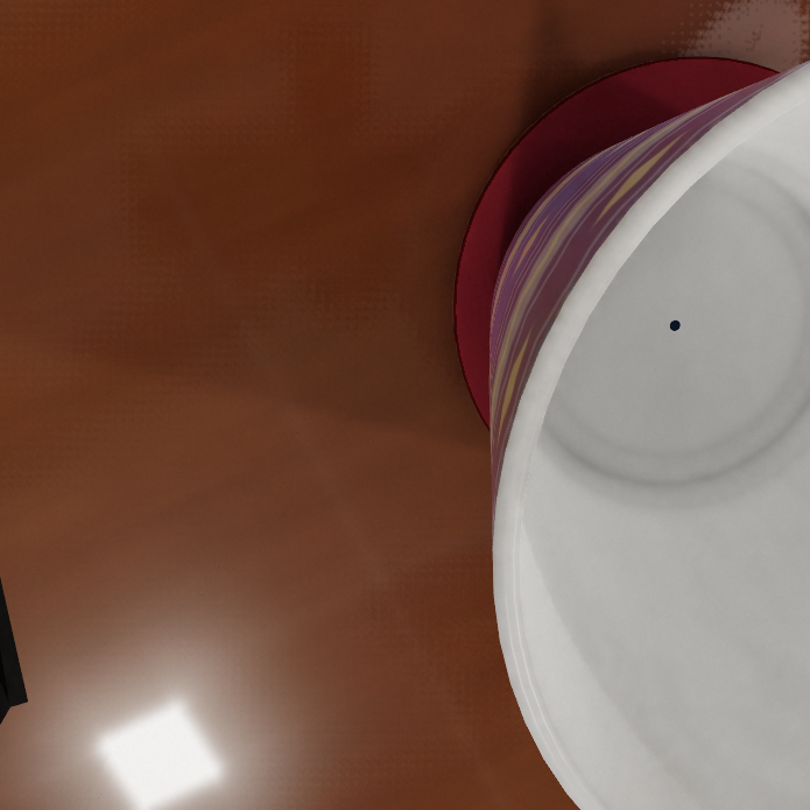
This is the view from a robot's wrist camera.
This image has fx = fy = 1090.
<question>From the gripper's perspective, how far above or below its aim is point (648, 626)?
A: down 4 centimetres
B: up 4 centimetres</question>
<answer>A: down 4 centimetres</answer>
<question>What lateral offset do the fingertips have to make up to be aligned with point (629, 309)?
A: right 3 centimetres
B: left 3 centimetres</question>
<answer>A: right 3 centimetres</answer>
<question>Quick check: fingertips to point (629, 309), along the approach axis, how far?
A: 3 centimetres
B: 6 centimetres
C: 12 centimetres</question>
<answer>C: 12 centimetres</answer>
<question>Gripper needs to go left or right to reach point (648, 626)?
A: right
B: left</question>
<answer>A: right</answer>
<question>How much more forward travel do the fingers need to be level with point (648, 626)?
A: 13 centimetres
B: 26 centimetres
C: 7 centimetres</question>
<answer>C: 7 centimetres</answer>
